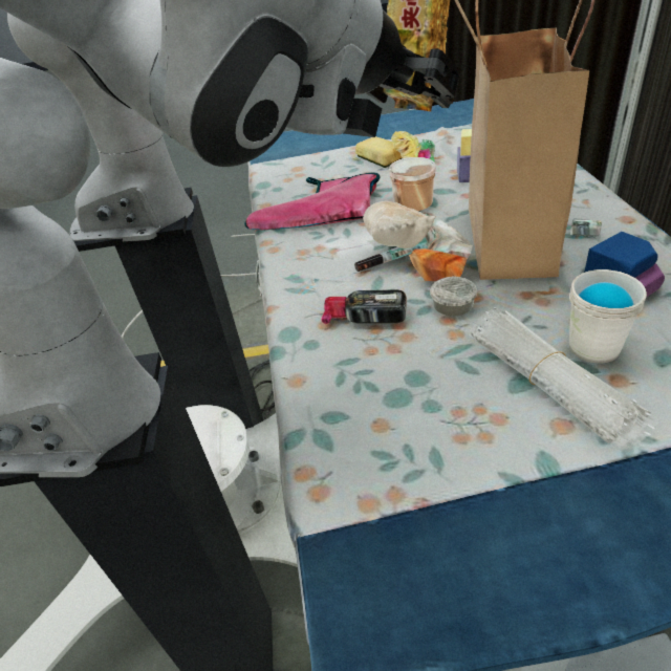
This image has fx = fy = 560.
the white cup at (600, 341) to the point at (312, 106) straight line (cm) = 39.3
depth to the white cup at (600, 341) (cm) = 61.3
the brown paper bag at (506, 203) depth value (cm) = 71.3
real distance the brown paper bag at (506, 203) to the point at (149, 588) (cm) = 72.1
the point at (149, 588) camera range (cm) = 80.0
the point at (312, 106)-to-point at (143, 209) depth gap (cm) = 50.1
